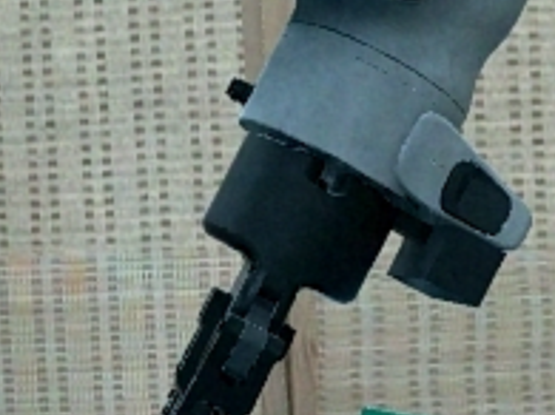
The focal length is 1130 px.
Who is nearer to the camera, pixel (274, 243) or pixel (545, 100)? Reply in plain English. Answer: Pixel (274, 243) is in front.
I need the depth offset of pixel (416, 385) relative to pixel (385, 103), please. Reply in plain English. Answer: Roughly 2.5 ft farther from the camera.
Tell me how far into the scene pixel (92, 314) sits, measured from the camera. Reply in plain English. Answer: Maybe 4.1 ft.
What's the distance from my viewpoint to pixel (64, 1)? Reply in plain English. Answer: That's 4.2 ft.
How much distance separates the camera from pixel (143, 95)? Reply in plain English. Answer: Roughly 4.1 ft.
